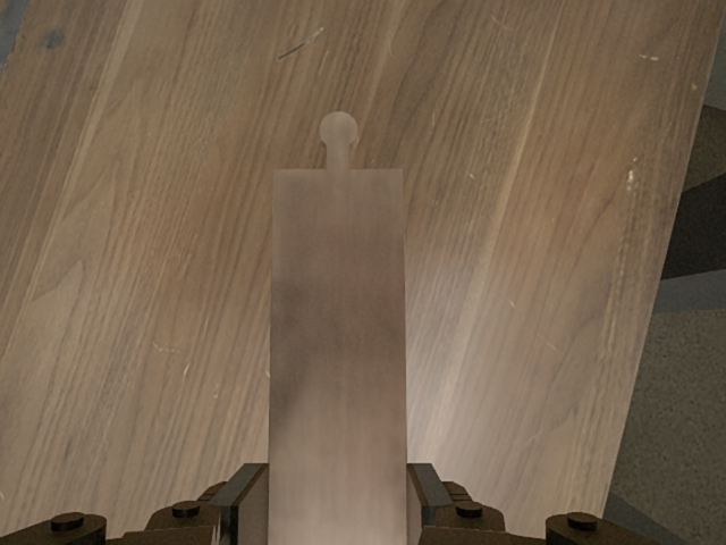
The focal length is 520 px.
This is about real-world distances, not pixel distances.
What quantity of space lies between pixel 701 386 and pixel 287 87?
4.025 ft

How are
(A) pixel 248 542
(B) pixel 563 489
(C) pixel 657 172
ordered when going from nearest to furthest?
(A) pixel 248 542 → (B) pixel 563 489 → (C) pixel 657 172

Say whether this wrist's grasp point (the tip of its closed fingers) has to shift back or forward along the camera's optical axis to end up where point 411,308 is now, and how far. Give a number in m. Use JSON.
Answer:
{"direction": "forward", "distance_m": 0.206}

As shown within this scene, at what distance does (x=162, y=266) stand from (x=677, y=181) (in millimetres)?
346

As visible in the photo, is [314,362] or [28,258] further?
[28,258]

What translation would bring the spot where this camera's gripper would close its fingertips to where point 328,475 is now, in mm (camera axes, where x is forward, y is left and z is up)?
(2, 2, 8)

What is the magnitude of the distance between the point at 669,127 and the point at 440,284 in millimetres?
188

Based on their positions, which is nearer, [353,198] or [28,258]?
[353,198]

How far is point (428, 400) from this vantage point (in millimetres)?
330

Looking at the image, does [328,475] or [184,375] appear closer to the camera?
[328,475]

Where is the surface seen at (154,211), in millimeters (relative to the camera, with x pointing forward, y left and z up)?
(346, 139, 40)

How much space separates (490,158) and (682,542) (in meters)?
0.729

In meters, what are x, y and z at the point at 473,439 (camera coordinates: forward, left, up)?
(0.327, -0.070, -0.105)

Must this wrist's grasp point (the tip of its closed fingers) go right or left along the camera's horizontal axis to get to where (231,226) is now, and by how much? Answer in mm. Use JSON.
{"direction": "left", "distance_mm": 81}

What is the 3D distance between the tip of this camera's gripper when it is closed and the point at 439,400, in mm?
208

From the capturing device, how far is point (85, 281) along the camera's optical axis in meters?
0.341

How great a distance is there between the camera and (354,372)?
0.446ft

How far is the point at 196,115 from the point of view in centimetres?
35.3

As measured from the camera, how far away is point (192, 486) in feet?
1.067

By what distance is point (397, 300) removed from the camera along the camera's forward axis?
138mm

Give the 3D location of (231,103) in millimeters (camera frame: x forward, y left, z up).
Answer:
(354, 90, 115)

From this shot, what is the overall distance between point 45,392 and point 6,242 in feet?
0.338

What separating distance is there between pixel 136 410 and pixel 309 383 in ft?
0.794

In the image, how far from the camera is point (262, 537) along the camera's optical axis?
12.4 cm

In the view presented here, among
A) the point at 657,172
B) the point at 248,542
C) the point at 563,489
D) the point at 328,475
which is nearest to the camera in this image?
the point at 248,542

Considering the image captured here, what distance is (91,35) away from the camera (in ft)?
1.183

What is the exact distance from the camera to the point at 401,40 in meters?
0.358
